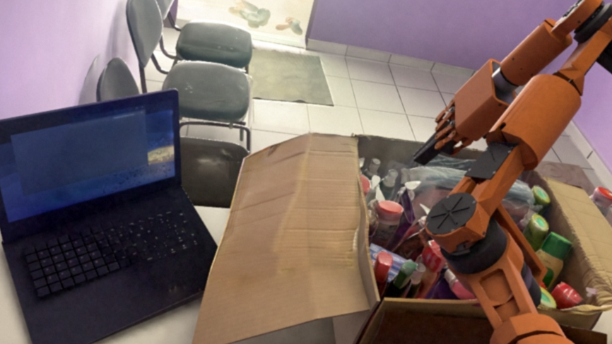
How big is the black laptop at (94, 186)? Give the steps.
Real size ≈ 38.4 cm
Edge pixels: (73, 106), (131, 327)
Size in pixels = sqrt((131 - 73)^2 + (327 - 106)^2) = 228 px
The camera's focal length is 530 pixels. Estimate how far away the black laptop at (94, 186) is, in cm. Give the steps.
Depth = focal length * real size / size in pixels = 530 * 38.4 / 228 = 89.3 cm
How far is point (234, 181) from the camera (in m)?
1.91
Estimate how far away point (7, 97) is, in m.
1.02
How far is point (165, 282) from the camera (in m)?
0.93
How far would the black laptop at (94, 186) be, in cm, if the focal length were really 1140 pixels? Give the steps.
Depth = focal length * real size / size in pixels = 1140 * 38.4 / 228 = 192.0 cm
